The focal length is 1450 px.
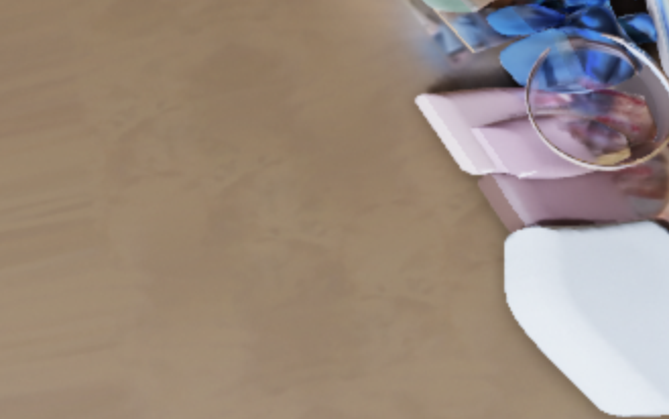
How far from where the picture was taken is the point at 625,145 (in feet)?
2.951

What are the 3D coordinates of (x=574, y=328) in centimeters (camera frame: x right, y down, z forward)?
(14.6, 7.3, 87.4)

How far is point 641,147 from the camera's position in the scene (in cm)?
89.9

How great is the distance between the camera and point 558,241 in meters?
0.888

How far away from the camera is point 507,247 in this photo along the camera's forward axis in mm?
912

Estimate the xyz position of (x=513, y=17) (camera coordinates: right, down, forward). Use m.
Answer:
(0.116, -0.125, 0.935)

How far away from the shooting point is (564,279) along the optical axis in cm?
88.1

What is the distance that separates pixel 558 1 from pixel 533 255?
6.72 inches

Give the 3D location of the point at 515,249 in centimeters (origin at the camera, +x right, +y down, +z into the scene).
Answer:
(11.4, 2.5, 90.6)

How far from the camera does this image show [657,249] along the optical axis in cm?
87.6

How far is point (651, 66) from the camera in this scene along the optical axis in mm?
913

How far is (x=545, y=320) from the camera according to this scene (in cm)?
88.6

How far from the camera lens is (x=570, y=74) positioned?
90.9cm
